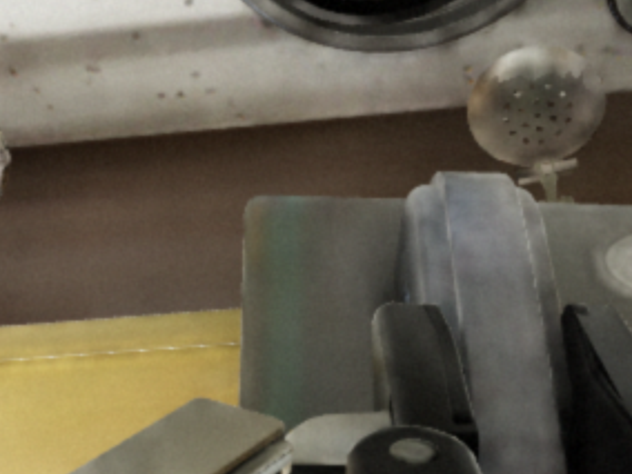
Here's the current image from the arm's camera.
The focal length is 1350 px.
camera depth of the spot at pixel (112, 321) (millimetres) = 263
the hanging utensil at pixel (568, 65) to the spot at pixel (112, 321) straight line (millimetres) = 231
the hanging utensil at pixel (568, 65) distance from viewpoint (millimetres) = 446
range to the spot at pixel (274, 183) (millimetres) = 517
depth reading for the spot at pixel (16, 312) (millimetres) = 482
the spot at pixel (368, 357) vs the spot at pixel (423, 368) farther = spot at pixel (368, 357)
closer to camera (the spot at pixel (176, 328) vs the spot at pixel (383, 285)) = spot at pixel (383, 285)
